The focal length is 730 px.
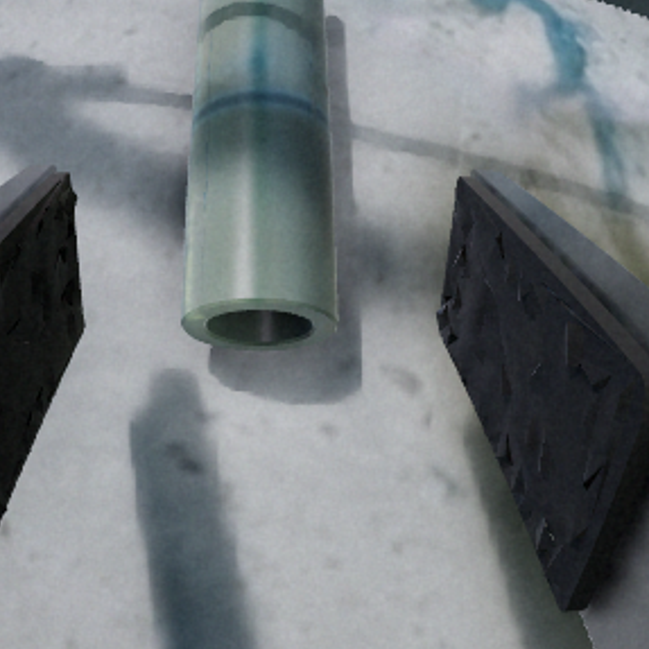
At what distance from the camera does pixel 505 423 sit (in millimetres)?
70

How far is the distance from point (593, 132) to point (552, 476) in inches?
4.36

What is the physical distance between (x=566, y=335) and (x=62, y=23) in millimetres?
134

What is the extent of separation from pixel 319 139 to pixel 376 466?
54 millimetres

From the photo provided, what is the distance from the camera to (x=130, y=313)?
123 mm

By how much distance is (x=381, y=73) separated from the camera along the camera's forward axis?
0.476ft

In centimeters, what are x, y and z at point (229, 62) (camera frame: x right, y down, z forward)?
(-1.5, -4.4, 11.5)

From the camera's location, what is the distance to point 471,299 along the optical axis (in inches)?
3.26

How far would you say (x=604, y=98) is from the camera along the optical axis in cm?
15.0

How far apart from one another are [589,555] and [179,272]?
93 millimetres

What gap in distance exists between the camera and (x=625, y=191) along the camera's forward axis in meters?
0.142

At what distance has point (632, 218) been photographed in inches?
5.52

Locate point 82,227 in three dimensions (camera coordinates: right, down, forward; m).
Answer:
(-0.044, -0.019, 0.128)

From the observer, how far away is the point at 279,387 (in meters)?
0.121
